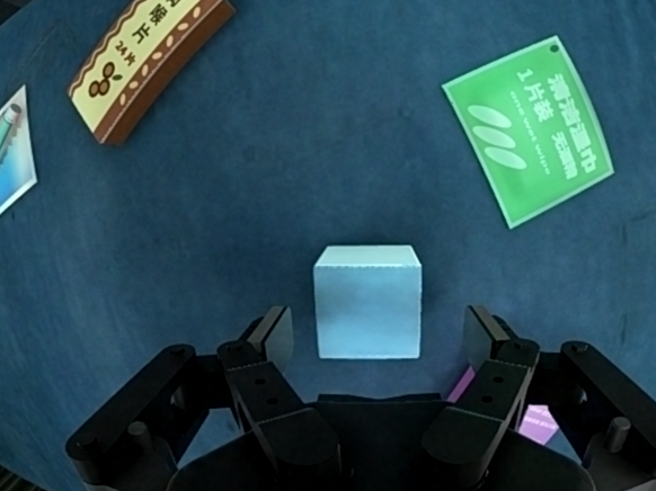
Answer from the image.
> Would the gripper still be short of the green flat packet after advancing 8 cm in the direction it points? Yes or no?
no
> Side offset from my fingertips to the green flat packet?
right by 10.2 cm
> Where's the light blue cube relative to you, gripper frame, all three ways?
left by 0.2 cm, up by 0.4 cm, forward by 1.5 cm
